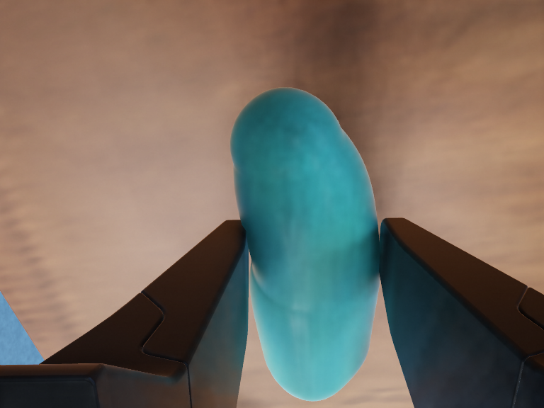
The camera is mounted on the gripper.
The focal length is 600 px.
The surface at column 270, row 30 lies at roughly 11.9 centimetres from the camera.
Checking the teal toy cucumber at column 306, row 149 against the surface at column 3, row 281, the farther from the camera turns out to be the surface at column 3, row 281.
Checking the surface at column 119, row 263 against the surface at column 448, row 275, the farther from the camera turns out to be the surface at column 119, row 263.
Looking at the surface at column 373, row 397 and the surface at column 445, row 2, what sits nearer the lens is the surface at column 445, row 2.
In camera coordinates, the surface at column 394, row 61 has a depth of 11.9 centimetres.
